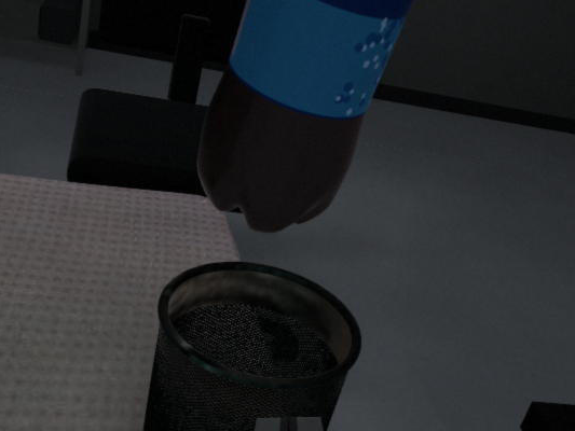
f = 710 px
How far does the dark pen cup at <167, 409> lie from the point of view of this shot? Around 294 millimeters.
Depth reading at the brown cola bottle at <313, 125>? Around 232 millimeters.
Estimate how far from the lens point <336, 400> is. Around 303 millimeters.
